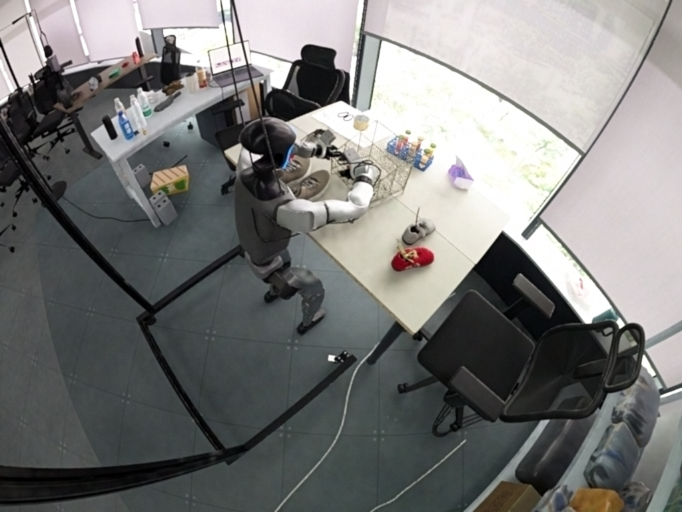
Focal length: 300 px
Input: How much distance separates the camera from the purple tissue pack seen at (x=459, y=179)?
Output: 1.3 metres
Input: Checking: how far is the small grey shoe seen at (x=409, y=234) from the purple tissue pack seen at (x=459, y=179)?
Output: 0.5 metres
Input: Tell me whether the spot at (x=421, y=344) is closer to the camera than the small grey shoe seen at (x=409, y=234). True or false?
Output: false
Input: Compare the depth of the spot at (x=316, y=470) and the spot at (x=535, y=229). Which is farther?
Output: the spot at (x=535, y=229)
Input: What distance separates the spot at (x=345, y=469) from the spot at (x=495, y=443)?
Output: 0.9 metres
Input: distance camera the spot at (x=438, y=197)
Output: 1.3 metres
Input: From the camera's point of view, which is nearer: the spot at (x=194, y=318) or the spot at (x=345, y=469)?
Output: the spot at (x=345, y=469)
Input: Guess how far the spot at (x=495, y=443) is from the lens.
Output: 1.4 metres
